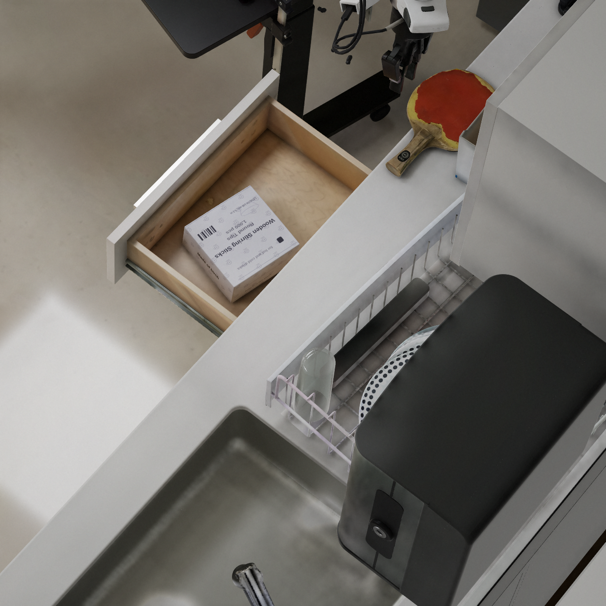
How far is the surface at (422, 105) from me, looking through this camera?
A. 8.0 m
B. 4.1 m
B
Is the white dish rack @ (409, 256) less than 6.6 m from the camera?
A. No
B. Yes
B
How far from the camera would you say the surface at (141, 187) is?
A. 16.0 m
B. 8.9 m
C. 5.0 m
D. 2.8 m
C
